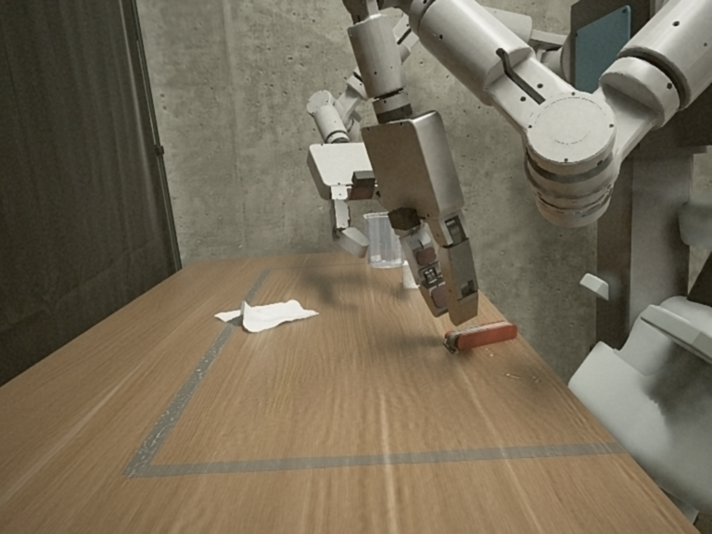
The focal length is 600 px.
[request] What is the depth separation between the spot at pixel 409,162 and the spot at pixel 29,39, the farther of the two, in inches?
[reply] 8.7
[request] What's the range from the camera to the white tissue @ 250,314, in inches?
[reply] 40.7
[request] How far does the camera sit from the spot at pixel 53,129, in inches?
[reply] 40.3
[request] depth from camera for the spot at pixel 435,100
Measure in inches.
[reply] 68.0
